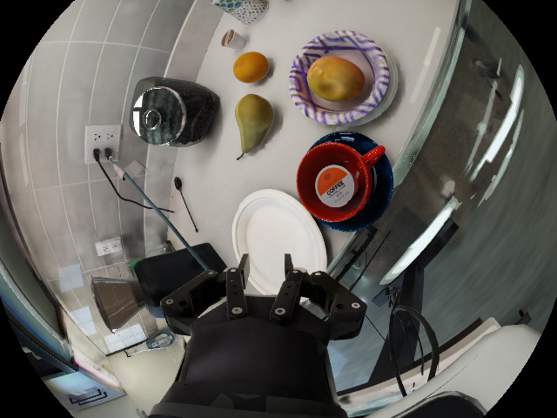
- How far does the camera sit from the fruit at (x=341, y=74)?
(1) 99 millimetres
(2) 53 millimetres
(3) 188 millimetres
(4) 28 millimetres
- (3)
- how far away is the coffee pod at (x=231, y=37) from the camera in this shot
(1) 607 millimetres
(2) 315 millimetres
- (2)
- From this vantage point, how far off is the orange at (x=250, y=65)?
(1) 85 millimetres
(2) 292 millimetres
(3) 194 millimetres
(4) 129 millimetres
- (2)
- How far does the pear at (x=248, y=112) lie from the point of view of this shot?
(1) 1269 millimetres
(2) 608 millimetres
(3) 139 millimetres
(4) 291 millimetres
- (4)
